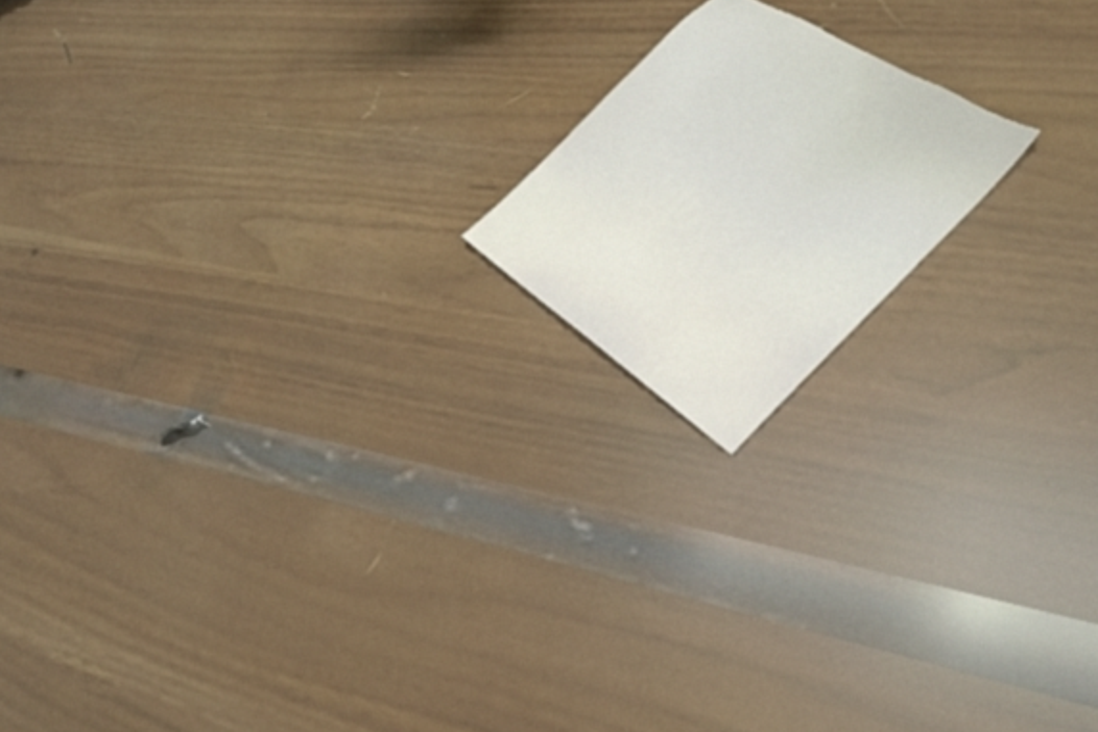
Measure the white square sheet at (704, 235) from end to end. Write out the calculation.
True size ≈ 15.5 cm
Endpoints: (597, 345), (878, 58)
Size in pixels = √((878 − 597)² + (345 − 58)²) = 402 px
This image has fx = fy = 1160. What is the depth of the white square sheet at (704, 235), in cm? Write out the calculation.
Distance = focal length × true size / size in pixels = 1160 × 15.5 / 402 = 44.7 cm
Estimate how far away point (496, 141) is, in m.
0.49
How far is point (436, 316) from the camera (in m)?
0.46
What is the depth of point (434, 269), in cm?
47.1
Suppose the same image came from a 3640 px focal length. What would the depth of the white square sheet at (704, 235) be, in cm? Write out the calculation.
Distance = focal length × true size / size in pixels = 3640 × 15.5 / 402 = 140.3 cm
